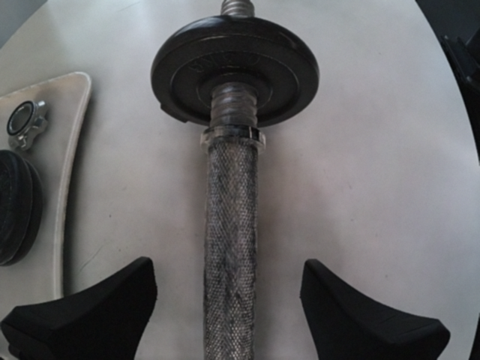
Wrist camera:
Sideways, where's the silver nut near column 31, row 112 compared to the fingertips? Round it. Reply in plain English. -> It's 18 cm to the left.
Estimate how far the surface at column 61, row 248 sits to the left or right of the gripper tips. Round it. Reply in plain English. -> From here, 11 cm to the left.
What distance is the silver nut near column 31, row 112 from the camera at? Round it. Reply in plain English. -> That's 15 cm.
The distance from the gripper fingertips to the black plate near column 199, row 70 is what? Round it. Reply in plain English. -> The fingertips are 10 cm from the black plate near column 199, row 70.
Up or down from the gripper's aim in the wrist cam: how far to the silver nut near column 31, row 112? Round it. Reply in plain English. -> Estimate: 9 cm up.
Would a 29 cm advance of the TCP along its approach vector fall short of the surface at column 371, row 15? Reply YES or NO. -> NO.
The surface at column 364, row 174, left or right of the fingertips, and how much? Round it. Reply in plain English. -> From here, 10 cm to the right.
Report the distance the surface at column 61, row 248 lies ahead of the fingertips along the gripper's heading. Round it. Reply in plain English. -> Around 2 cm to go.
